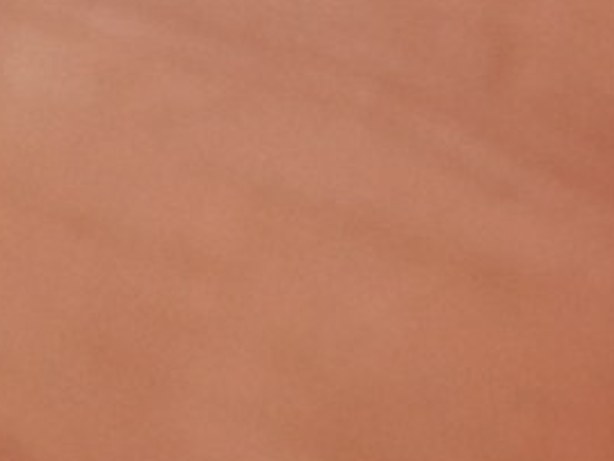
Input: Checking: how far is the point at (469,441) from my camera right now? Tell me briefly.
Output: Relative to the camera, the point at (469,441) sits at a depth of 20.0cm.
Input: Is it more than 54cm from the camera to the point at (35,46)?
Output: No.
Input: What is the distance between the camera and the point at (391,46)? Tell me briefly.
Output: Along the camera's viewing axis, the point at (391,46) is 20.7cm out.
